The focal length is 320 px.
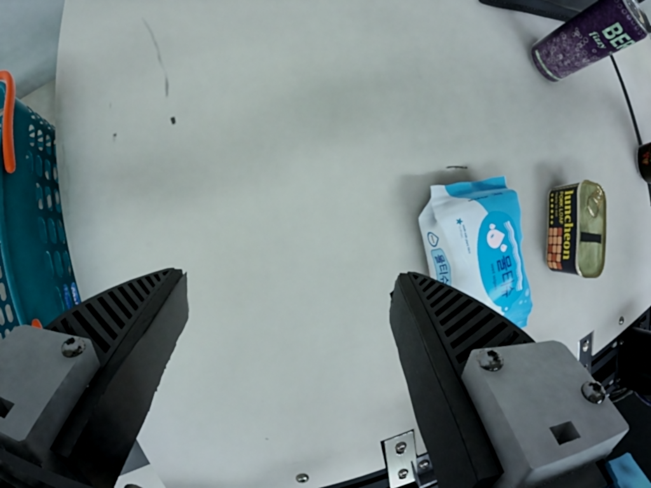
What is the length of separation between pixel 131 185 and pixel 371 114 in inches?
8.51

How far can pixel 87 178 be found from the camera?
23.0cm

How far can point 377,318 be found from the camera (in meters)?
0.27

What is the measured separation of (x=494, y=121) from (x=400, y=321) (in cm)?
27.3

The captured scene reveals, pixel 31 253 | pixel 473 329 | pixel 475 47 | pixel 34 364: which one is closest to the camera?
pixel 34 364

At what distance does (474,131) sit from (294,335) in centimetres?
25.3

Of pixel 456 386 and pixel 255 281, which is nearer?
pixel 456 386

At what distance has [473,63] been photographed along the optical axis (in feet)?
0.92

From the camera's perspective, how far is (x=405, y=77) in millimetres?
270

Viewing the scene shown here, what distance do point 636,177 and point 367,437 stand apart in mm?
531

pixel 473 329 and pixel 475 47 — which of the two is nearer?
pixel 473 329

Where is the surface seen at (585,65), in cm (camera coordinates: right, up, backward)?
(28.7, 19.7, -23.6)

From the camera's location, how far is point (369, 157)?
0.27 m

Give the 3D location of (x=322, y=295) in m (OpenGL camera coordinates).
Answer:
(-0.002, -0.042, -0.263)

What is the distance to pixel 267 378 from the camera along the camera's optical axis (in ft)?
0.84

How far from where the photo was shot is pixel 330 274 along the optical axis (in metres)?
0.26

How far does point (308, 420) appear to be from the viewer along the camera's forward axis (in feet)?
0.86
